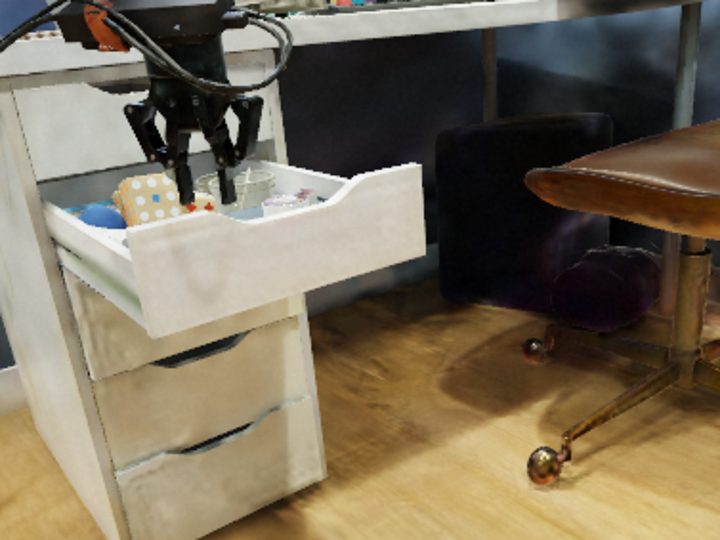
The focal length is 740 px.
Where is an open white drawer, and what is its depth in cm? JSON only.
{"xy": [352, 241], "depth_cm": 77.1}
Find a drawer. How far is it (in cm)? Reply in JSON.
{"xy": [243, 464], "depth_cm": 116.2}
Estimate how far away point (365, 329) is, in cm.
193.1
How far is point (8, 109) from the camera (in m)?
0.844
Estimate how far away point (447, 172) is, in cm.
188.6
